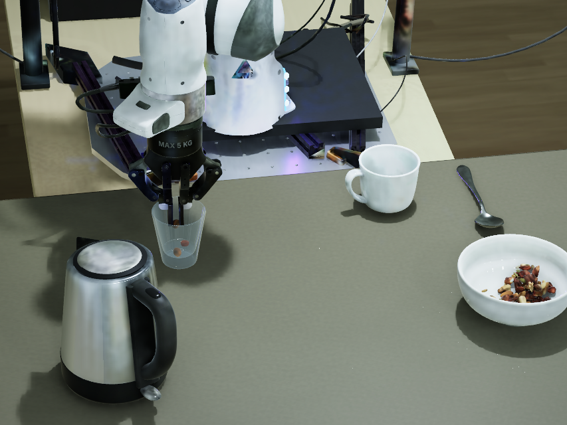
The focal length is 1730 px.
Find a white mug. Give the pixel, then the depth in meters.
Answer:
[388, 171], 2.601 meters

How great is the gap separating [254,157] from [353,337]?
0.559m

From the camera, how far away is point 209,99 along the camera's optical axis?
276.0 cm

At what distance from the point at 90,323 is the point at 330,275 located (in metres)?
0.431

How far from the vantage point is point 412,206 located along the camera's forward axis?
2.580m

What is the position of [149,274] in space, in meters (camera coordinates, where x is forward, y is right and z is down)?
(2.130, -0.165, 0.077)

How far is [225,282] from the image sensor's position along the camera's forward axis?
2412mm

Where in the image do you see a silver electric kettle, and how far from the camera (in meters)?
(127, 323), 2.129 meters

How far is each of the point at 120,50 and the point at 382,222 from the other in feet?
2.495

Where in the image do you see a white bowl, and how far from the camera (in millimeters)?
[512, 252], 2406 millimeters

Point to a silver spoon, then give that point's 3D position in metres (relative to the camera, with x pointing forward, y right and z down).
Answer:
[464,174], at (2.651, 0.278, -0.059)

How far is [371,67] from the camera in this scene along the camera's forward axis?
3.067m

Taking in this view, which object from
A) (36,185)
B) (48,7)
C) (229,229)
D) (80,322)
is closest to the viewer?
(80,322)

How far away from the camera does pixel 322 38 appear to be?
3.035 metres

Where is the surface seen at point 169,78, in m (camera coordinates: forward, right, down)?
(2.248, -0.149, -0.175)

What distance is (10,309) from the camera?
7.710 feet

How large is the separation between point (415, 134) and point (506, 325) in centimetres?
61.8

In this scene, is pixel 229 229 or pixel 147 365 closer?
pixel 147 365

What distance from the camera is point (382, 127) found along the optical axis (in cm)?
287.9

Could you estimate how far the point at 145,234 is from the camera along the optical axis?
2.507 metres

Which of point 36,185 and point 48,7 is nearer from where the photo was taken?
point 36,185
